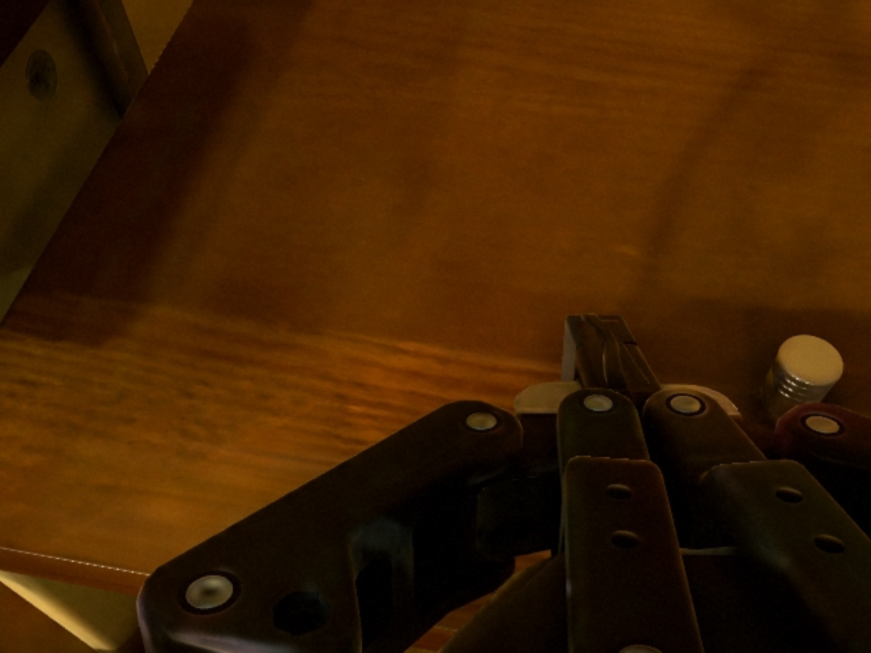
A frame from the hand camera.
The left-right offset of the spot at (247,106) with respect to the end effector is 3.3 in left.
The forward offset of the spot at (721,248) from the gripper's fingertips along the tool axis is 1.3 in.
For the fingers to line up with the spot at (588,256), the hand should shift 0.2 in right.
The end-effector-frame vertical offset from the gripper line to the spot at (247,106) comes out to 1.5 in up.
The lateral offset of the spot at (721,248) from the gripper fingertips is 1.4 in right.
